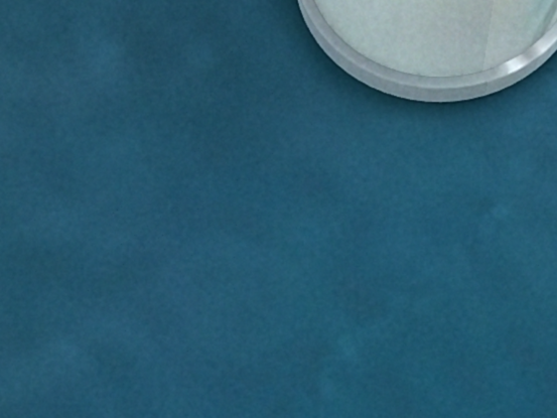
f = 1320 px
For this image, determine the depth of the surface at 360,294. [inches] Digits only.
9.6

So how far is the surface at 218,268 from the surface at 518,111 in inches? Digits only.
2.5

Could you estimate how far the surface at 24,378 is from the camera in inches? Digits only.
9.6

